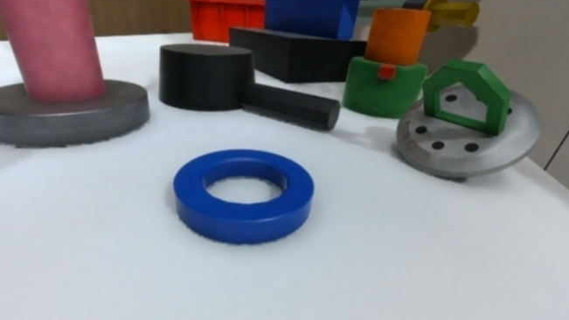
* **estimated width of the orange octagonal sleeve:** 0.028 m
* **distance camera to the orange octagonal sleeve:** 0.147 m
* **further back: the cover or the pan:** The pan
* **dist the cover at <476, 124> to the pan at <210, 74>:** 0.117 m
